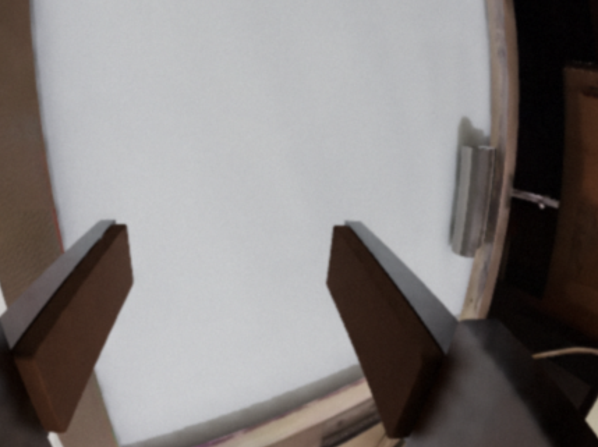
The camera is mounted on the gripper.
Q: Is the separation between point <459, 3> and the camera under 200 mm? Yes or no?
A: no
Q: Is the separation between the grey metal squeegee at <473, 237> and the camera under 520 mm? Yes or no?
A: yes
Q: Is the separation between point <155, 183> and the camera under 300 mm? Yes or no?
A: yes
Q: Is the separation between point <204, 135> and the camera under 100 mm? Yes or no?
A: no
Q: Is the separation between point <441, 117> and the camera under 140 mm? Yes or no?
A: no
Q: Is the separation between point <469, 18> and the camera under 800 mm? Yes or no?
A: yes
